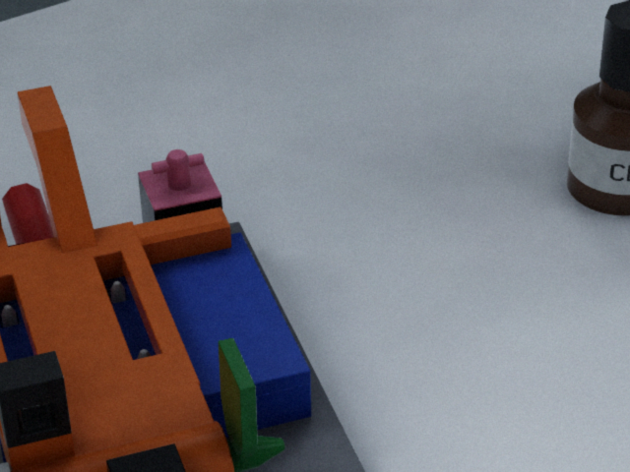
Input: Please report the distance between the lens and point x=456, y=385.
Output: 22.1 in.
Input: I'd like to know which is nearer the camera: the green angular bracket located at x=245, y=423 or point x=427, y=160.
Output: The green angular bracket located at x=245, y=423.
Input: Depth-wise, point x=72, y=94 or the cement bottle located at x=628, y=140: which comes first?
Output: The cement bottle located at x=628, y=140.
